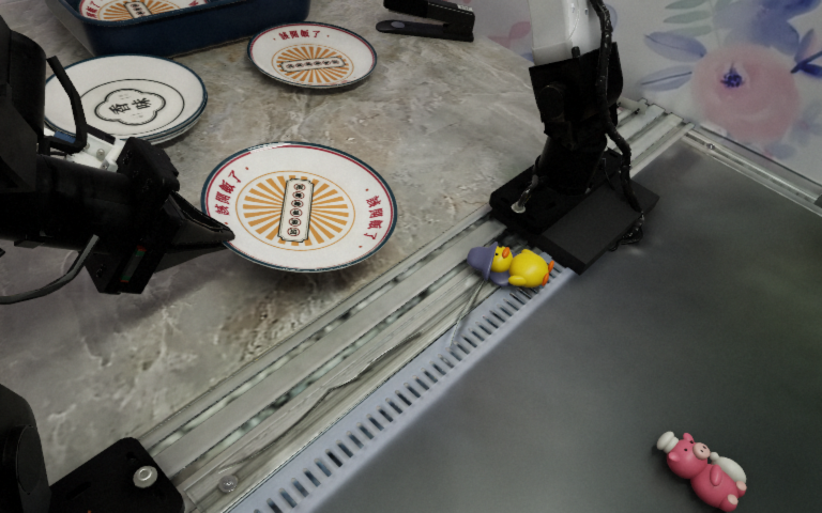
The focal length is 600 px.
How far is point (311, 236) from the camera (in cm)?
54.2
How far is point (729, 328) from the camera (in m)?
0.605
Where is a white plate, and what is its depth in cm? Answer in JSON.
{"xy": [307, 202], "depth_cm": 57.2}
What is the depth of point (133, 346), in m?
0.500
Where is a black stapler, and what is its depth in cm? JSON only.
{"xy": [463, 18], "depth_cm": 93.5}
